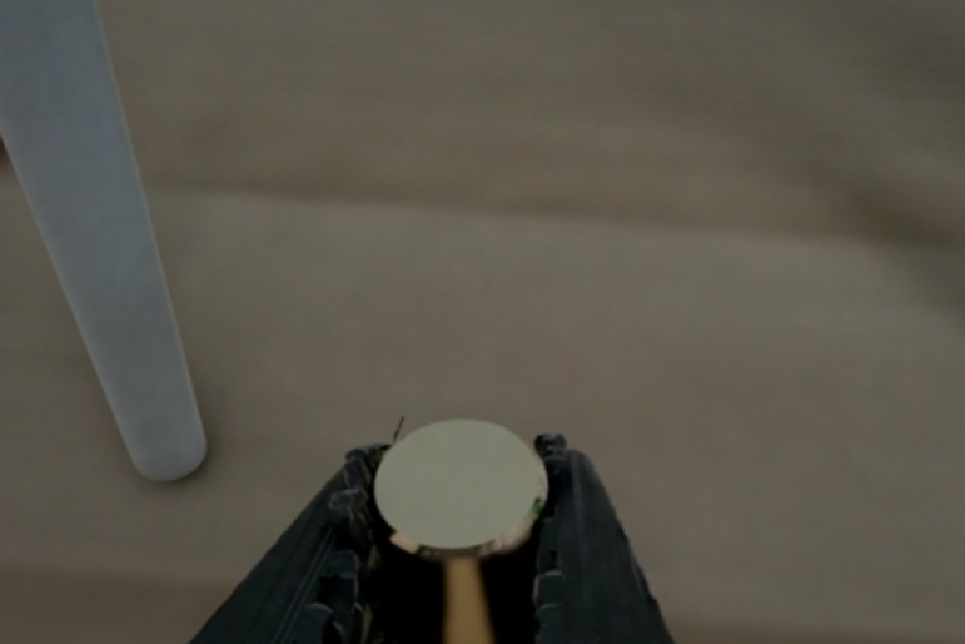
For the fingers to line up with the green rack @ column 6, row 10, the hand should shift 5.1 cm to the left.
